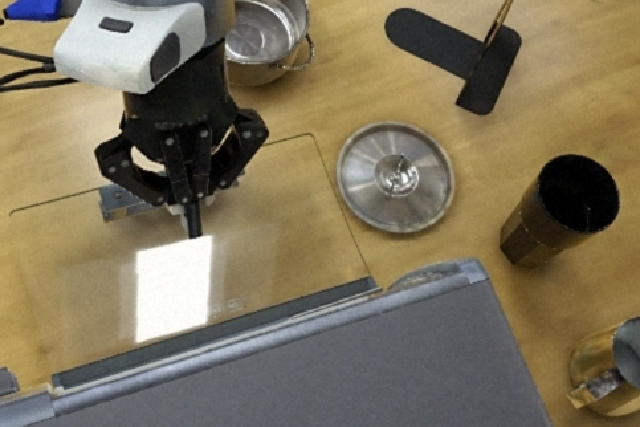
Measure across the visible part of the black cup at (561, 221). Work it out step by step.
Physical size ≈ 7.4 cm
Edges: (534, 179), (578, 246)
Size in pixels = √((578 − 534)² + (246 − 179)²) = 80 px
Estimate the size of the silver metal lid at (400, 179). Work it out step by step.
Physical size ≈ 12.1 cm
Edges: (340, 149), (450, 204)
Size in pixels = √((450 − 340)² + (204 − 149)²) = 123 px
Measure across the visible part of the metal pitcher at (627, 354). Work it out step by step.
Physical size ≈ 8.4 cm
Edges: (627, 319), (627, 413)
Size in pixels = 413 − 319 = 94 px
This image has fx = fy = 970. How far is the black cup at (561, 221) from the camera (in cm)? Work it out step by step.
Distance = focal length × physical size ÷ size in pixels = 970 × 7.4 ÷ 80 = 89.7 cm
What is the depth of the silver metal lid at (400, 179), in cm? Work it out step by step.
Distance = focal length × physical size ÷ size in pixels = 970 × 12.1 ÷ 123 = 95.4 cm
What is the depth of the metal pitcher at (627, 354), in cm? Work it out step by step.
Distance = focal length × physical size ÷ size in pixels = 970 × 8.4 ÷ 94 = 86.7 cm
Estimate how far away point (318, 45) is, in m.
1.017
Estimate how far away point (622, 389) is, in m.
0.838
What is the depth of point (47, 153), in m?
0.929
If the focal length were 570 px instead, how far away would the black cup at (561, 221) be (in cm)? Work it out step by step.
Distance = focal length × physical size ÷ size in pixels = 570 × 7.4 ÷ 80 = 52.7 cm
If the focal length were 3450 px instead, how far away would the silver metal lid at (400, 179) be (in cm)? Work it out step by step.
Distance = focal length × physical size ÷ size in pixels = 3450 × 12.1 ÷ 123 = 339.4 cm
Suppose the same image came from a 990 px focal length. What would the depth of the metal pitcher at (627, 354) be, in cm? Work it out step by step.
Distance = focal length × physical size ÷ size in pixels = 990 × 8.4 ÷ 94 = 88.5 cm
